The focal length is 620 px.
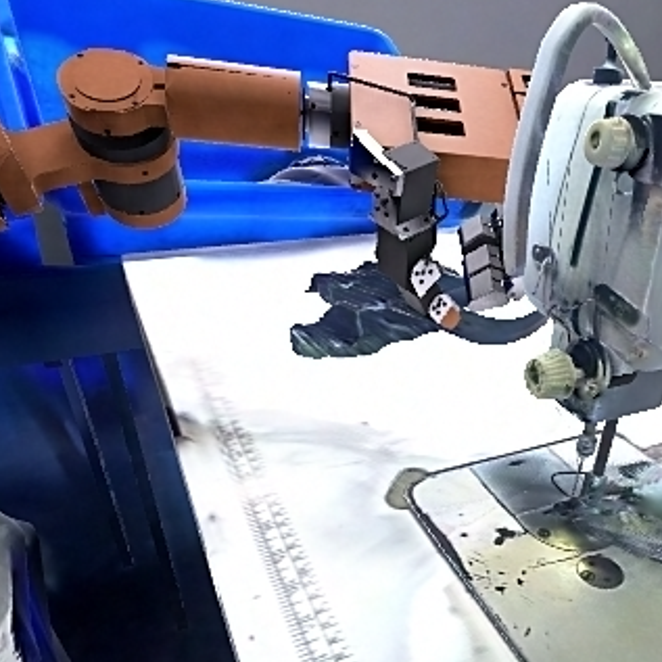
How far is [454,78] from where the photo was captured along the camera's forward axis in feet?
1.713

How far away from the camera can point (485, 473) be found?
385 millimetres

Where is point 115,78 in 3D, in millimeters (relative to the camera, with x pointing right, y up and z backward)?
(-131, 156, -498)

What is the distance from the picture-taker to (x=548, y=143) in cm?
28.6

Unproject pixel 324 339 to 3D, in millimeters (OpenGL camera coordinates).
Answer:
(4, -15, -538)

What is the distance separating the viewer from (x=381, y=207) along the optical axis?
0.449 m

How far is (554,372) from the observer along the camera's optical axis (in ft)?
0.789

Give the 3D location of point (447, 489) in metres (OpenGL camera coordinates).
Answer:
(0.078, -0.101, -0.371)

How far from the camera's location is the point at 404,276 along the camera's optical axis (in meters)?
0.471

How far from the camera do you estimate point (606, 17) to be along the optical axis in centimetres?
23.0

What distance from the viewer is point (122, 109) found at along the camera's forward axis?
48.6 cm

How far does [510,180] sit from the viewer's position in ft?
0.823
